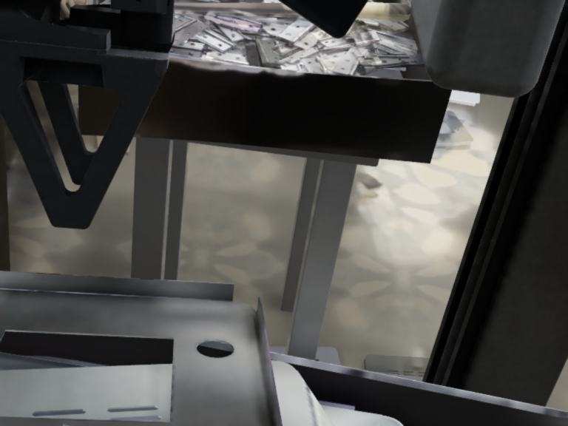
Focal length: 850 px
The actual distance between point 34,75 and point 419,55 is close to 760 millimetres.
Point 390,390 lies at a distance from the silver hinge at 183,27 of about 661 millimetres.
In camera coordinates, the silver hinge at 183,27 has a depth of 964 millimetres.
